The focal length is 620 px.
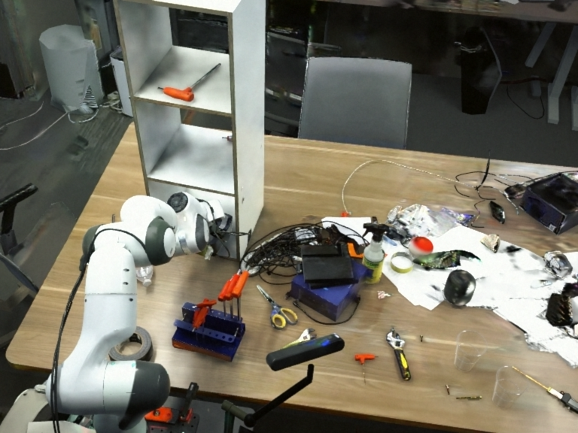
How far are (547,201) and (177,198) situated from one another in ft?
4.439

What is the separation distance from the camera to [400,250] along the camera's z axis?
2.195 metres

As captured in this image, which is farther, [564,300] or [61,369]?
[564,300]

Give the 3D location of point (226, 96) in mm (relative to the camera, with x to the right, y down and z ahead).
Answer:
(-175, -339, 1761)

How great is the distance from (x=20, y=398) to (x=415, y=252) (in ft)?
4.233

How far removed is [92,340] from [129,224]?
279 millimetres

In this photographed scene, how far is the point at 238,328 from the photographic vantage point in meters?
1.870

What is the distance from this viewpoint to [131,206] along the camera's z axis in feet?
4.914

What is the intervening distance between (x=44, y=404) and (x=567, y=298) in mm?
1606

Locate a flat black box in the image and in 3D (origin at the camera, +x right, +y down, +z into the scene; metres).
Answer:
[324, 262], at (0.114, 0.147, 1.986)

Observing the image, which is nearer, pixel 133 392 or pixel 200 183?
pixel 133 392

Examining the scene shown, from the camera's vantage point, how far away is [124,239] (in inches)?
55.45

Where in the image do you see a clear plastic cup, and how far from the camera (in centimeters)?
(473,340), 184.7 centimeters

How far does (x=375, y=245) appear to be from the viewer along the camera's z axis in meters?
1.974

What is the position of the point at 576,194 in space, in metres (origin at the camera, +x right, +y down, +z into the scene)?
(1.064, -0.082, 2.313)

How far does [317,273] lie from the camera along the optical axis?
1.954 m

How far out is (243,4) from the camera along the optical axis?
5.150 ft

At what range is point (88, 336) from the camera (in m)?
1.301

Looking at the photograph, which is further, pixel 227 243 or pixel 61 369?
pixel 227 243

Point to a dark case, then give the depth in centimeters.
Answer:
(559, 197), 230.1 centimeters

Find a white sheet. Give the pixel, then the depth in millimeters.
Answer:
[428,286], 2086 millimeters
